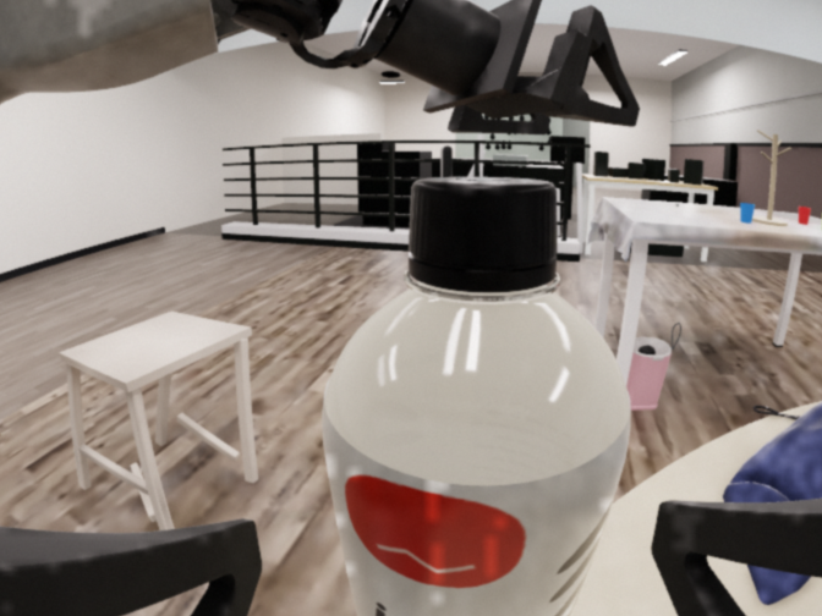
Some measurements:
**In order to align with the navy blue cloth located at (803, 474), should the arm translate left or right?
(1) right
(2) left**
1

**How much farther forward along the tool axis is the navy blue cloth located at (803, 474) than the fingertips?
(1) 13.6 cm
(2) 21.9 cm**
1

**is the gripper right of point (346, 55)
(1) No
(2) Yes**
2

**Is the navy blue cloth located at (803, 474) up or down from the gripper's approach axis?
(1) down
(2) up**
1

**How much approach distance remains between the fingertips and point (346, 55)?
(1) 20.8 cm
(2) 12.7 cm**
2

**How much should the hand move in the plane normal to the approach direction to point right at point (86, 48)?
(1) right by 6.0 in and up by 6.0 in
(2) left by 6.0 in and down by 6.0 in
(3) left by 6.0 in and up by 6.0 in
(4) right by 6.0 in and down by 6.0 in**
3

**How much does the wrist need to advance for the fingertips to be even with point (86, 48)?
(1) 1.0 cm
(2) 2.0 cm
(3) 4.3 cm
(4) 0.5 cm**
3

